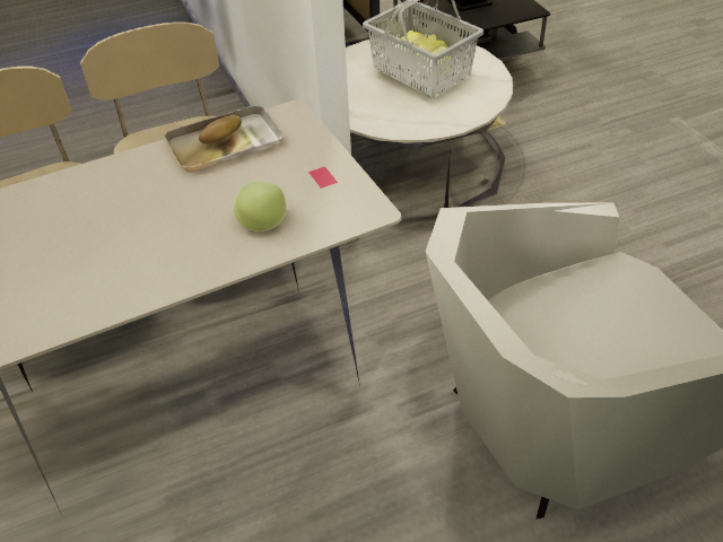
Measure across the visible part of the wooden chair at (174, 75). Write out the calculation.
Real size: about 42.3 cm
Edge pixels: (97, 99), (219, 62)
Size in the image = sqrt((219 - 97)^2 + (99 - 62)^2) = 127 px
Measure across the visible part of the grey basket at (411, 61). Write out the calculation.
Real size: about 40.5 cm
Edge pixels: (378, 69), (470, 23)
Size in the image = sqrt((470 - 378)^2 + (69 - 23)^2) = 103 px
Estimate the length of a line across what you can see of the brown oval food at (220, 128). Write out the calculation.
Real size: about 13.6 cm
Edge pixels: (198, 140), (240, 119)
Size in the image = sqrt((240 - 198)^2 + (140 - 119)^2) = 47 px
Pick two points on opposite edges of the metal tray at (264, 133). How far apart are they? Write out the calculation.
Real size: about 30.0 cm
Edge pixels: (172, 153), (274, 123)
Size in the image = sqrt((274 - 172)^2 + (153 - 123)^2) = 106 px
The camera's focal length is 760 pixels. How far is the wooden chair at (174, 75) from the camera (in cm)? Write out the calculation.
Distance = focal length * real size / size in the image = 760 * 42.3 / 127 = 253.1 cm
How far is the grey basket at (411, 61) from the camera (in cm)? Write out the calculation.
Distance = focal length * real size / size in the image = 760 * 40.5 / 103 = 298.8 cm
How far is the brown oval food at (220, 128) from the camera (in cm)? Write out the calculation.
Distance = focal length * real size / size in the image = 760 * 13.6 / 47 = 219.9 cm
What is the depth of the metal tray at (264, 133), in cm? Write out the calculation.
Distance = focal length * real size / size in the image = 760 * 30.0 / 106 = 215.1 cm
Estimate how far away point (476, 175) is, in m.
3.196
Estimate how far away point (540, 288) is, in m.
2.199
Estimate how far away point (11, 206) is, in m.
1.985
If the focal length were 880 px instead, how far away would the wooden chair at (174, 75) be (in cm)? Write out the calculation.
Distance = focal length * real size / size in the image = 880 * 42.3 / 127 = 293.1 cm
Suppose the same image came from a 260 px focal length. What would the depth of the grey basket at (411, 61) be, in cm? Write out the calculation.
Distance = focal length * real size / size in the image = 260 * 40.5 / 103 = 102.2 cm
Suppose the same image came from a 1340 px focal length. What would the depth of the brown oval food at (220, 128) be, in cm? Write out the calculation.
Distance = focal length * real size / size in the image = 1340 * 13.6 / 47 = 387.7 cm
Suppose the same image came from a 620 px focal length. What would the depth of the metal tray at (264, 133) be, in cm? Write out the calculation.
Distance = focal length * real size / size in the image = 620 * 30.0 / 106 = 175.5 cm
